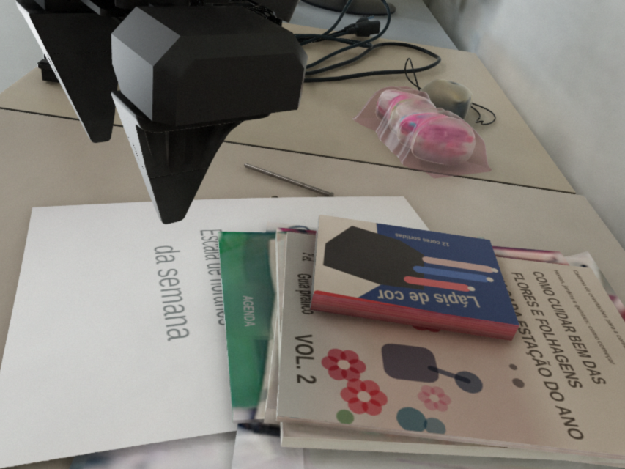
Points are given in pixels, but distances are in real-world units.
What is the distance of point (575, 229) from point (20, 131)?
50.7 cm

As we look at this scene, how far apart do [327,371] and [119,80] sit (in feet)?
0.533

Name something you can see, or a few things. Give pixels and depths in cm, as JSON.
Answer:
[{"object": "black cable", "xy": [366, 31], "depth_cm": 91.6}, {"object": "pink booklet", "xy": [567, 399], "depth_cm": 28.6}, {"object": "long black cables", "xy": [322, 70], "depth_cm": 76.1}, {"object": "long metal fastener", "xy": [286, 179], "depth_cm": 50.0}]

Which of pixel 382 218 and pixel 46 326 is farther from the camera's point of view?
pixel 382 218

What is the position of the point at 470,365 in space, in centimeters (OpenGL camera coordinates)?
(8.2, -6.8, -29.5)

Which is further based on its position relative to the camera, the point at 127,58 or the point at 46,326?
the point at 46,326

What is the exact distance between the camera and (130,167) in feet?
1.586

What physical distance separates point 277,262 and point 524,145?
1.394 ft

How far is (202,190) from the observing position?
470 mm

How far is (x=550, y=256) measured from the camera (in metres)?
0.403

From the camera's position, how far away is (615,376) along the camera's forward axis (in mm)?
305

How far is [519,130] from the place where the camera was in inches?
27.54

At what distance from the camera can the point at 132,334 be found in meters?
0.318

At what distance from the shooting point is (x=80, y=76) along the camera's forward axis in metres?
0.297

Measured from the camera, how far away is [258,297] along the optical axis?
0.350 meters

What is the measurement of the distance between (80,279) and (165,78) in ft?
0.708

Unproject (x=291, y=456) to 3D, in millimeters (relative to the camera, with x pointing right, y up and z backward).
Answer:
(-10, -104, -266)

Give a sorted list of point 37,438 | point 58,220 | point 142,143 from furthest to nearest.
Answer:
point 58,220 → point 37,438 → point 142,143
